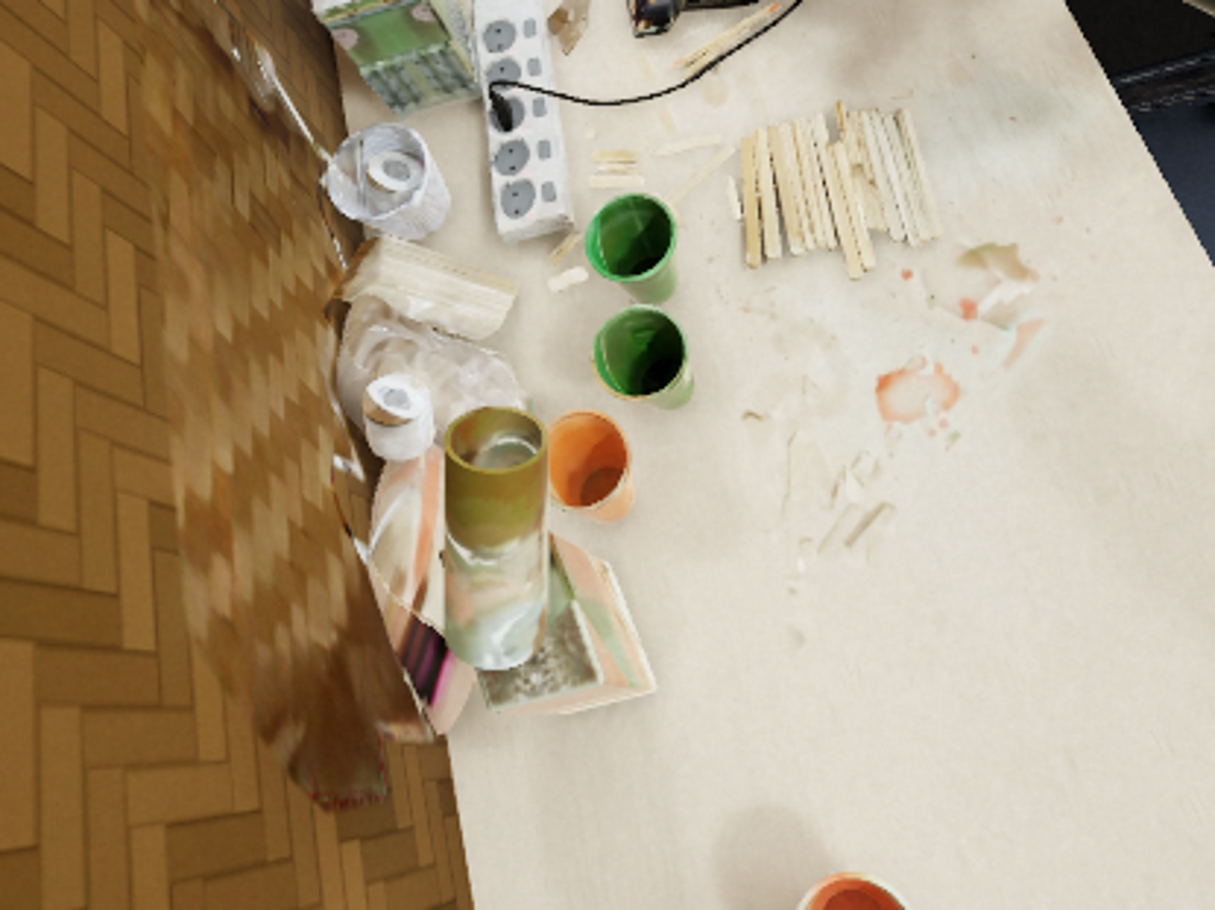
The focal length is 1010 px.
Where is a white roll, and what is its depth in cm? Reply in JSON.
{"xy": [393, 431], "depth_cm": 66.5}
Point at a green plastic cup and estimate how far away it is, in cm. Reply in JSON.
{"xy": [622, 238], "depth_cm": 78.1}
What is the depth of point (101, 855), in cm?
38.8
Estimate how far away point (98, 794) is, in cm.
39.7
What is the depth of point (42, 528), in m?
0.414
